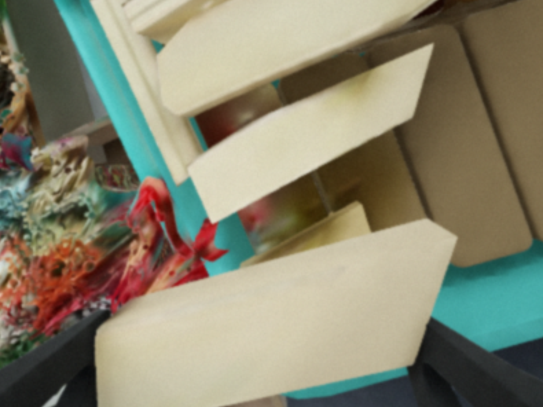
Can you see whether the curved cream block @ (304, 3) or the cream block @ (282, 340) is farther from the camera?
The curved cream block
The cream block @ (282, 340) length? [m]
0.095 m
